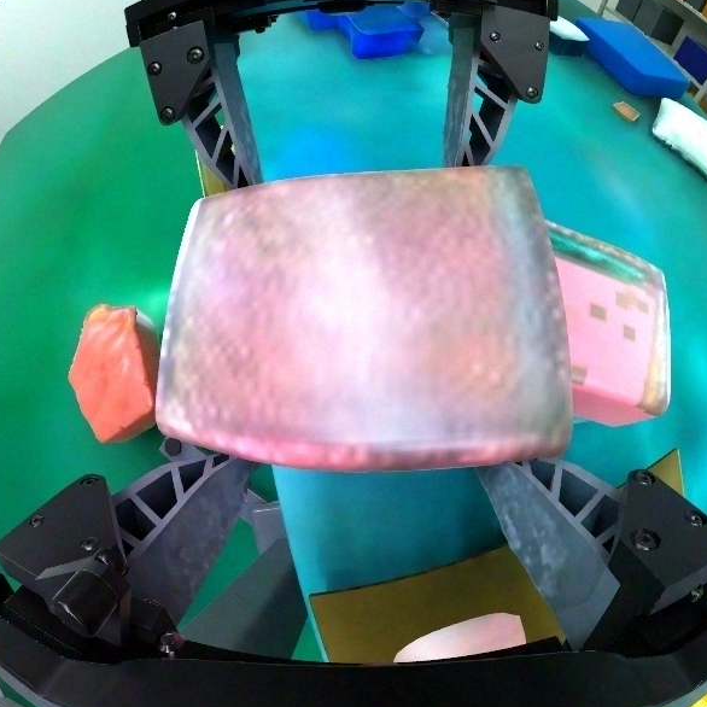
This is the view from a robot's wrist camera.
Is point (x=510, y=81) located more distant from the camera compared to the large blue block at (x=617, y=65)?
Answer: nope
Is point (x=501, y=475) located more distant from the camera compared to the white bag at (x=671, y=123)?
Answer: nope
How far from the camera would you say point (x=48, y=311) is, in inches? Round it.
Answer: 48 in
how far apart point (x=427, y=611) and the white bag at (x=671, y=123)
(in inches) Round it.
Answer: 34 in
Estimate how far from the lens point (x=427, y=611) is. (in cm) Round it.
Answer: 20 cm
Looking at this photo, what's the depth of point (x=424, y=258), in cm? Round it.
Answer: 10 cm
